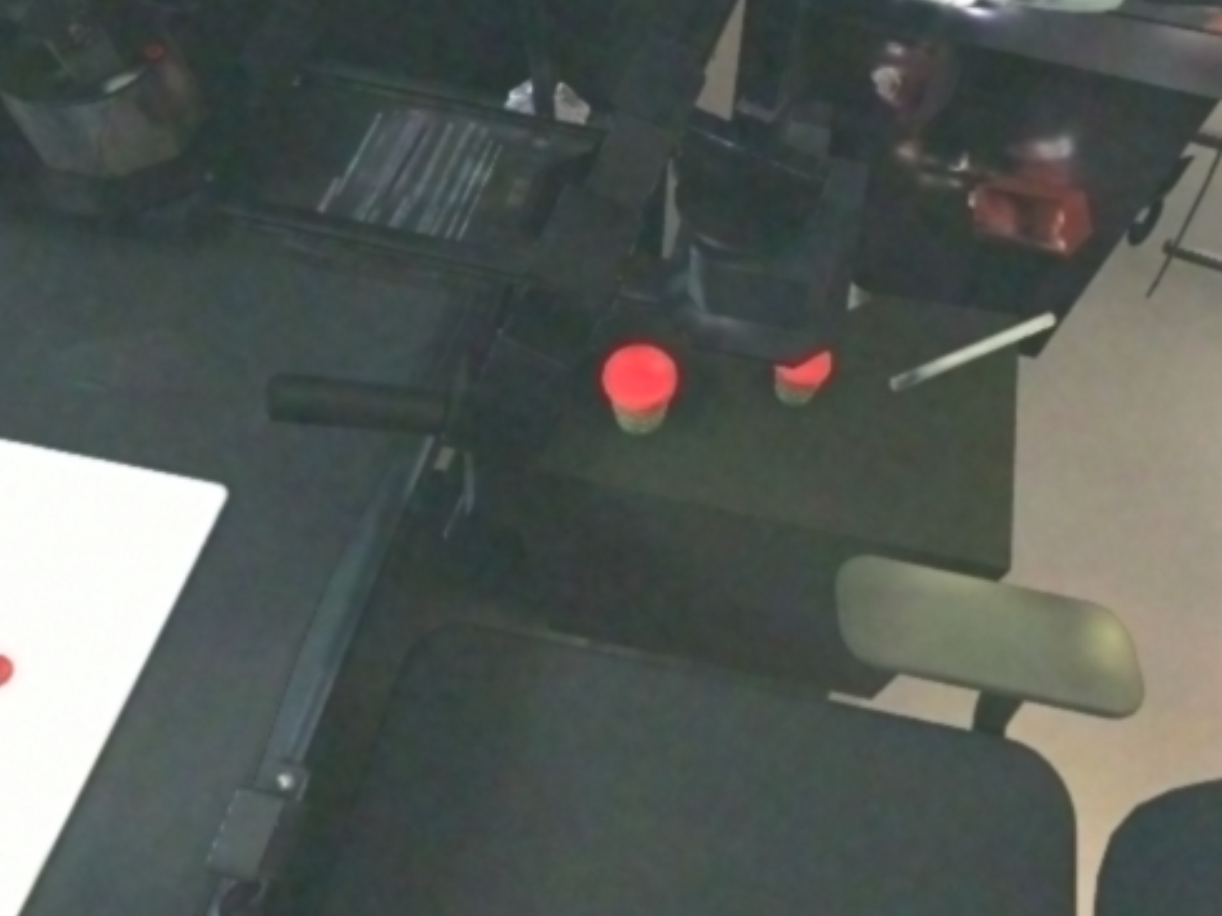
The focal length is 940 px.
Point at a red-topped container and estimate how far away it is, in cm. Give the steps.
Position in the image: (641, 367)
Opposite edges: (628, 346), (658, 426)
Span in pixels = sqrt((658 - 628)^2 + (426 - 346)^2) = 85 px
Actual span ≈ 8.3 cm
Distance = focal length * actual span / span in pixels = 940 * 8.3 / 85 = 91.8 cm
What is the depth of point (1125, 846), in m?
0.717
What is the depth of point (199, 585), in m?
0.629
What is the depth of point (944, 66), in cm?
112.5
